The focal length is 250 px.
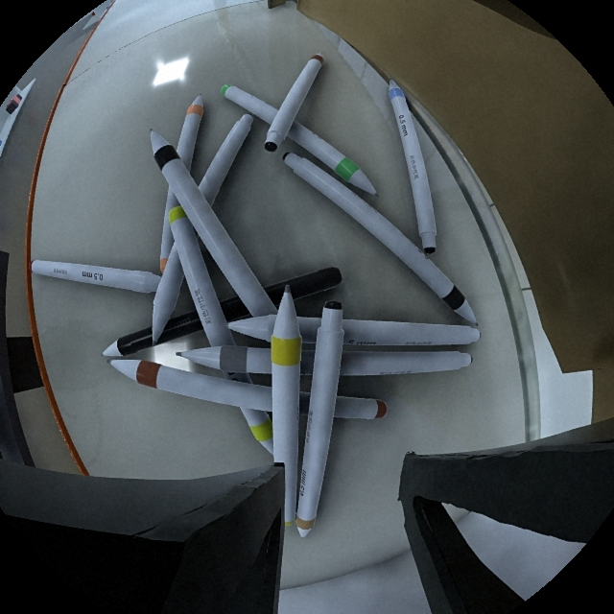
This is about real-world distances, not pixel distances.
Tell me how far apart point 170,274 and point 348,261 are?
82 millimetres

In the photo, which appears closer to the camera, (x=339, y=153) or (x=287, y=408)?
(x=287, y=408)

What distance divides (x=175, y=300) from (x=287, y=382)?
0.202ft

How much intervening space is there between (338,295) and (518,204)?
99 millimetres

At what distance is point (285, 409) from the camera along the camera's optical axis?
0.084 meters

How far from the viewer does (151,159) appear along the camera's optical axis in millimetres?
116

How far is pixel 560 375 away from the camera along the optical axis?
0.124 m

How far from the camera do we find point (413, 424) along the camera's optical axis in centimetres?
11.6

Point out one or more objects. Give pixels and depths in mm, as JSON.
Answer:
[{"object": "white marker", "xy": [188, 381], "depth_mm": 86}, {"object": "pen", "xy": [424, 224], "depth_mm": 114}]

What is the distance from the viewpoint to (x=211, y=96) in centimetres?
12.1

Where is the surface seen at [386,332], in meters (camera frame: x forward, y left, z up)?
(0.098, -0.032, -0.010)

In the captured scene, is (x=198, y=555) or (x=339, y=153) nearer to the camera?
(x=198, y=555)

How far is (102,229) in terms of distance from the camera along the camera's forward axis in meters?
0.112

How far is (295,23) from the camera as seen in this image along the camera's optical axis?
132mm

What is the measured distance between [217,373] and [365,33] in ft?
0.791

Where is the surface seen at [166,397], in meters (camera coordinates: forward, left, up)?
(0.110, 0.072, -0.046)

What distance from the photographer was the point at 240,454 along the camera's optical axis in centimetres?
11.0

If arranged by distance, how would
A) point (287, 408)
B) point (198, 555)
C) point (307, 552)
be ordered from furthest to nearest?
point (307, 552)
point (287, 408)
point (198, 555)
